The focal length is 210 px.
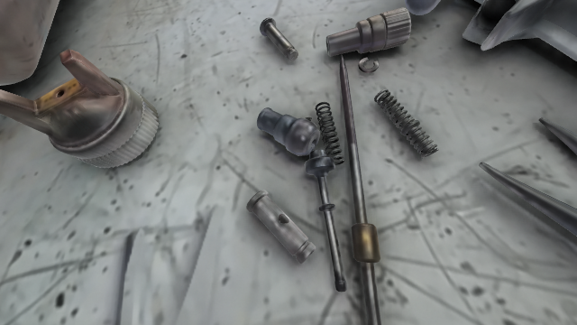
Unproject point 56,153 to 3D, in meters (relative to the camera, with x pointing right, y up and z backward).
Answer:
(-0.110, 0.004, -0.097)

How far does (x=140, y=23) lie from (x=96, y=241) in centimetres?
12.9

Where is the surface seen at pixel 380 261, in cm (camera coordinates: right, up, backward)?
(2.8, -3.0, -6.3)

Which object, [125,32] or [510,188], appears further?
[125,32]

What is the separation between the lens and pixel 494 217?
63 millimetres

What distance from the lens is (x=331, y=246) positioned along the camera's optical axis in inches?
2.49

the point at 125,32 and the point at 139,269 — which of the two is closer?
the point at 139,269

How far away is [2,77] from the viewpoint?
0.355 feet

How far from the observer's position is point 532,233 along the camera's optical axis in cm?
6.1

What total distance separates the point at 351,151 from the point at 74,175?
0.390ft

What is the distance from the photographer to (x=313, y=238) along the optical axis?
68 millimetres

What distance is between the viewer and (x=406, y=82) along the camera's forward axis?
8.6 cm

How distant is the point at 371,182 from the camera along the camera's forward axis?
7.2 centimetres

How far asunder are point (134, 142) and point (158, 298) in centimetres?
5.9

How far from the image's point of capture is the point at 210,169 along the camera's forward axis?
8.3 centimetres

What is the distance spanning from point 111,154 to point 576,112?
172 mm

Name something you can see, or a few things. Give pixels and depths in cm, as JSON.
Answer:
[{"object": "knurled knob", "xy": [377, 37], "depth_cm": 8.4}, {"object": "long fluid needle", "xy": [361, 238], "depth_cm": 6.0}, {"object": "dark grey headed pin", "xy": [269, 32], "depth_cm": 10.0}, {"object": "dark grey coil spring", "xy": [335, 153], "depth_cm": 7.7}, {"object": "short silver pin", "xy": [262, 208], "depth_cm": 6.6}, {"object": "dark valve plug", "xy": [291, 129], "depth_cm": 7.0}]

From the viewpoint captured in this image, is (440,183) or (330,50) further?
(330,50)
